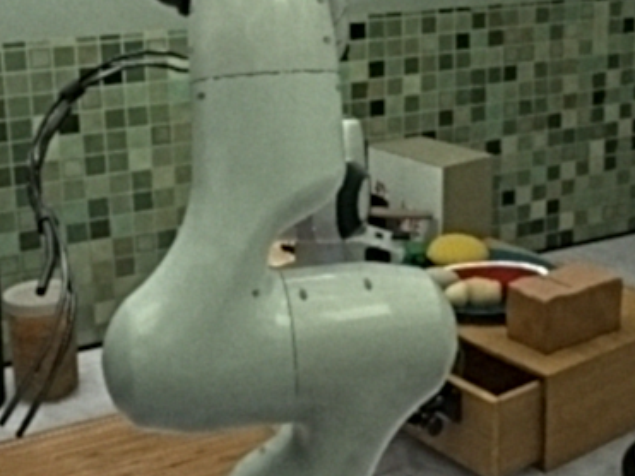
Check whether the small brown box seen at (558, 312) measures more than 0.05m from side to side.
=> yes
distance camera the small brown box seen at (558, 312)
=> The camera is 1.29m from the small brown box seen at (558, 312).
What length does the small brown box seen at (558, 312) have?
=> That's around 0.15m.
